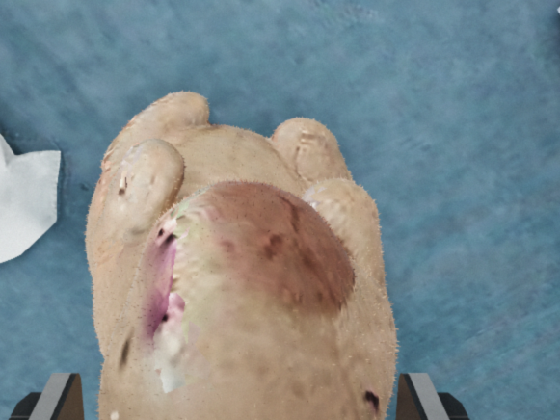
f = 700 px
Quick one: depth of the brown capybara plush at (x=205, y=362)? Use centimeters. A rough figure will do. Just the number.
18
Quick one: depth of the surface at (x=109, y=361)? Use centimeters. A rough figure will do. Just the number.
22
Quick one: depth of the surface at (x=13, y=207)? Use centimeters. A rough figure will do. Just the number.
39
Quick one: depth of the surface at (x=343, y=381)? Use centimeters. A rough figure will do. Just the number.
19
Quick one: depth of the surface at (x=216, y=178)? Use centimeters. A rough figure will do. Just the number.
30
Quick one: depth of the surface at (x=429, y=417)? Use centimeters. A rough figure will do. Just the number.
17
